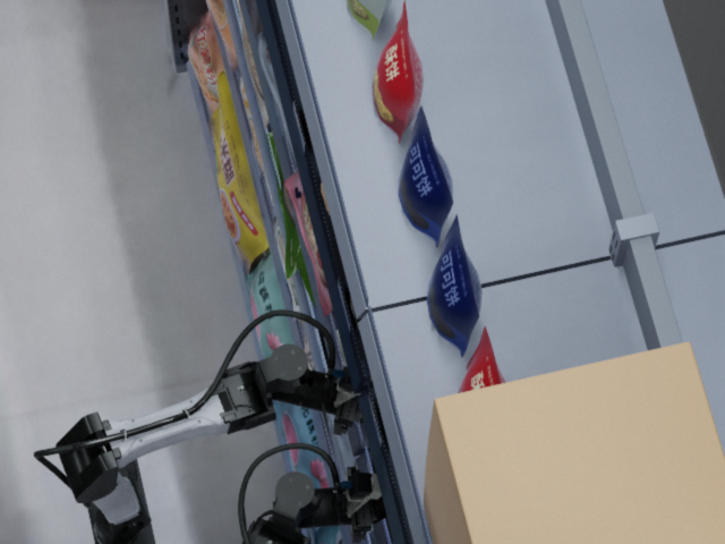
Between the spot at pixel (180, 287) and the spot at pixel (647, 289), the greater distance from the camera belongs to the spot at pixel (180, 287).
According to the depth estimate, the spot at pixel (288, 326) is 5.31m from the camera.
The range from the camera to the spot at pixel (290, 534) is 4.21m.
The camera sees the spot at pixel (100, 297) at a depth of 5.64m.
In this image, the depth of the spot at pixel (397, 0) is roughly 3.99m.
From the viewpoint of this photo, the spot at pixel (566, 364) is 3.79m away.
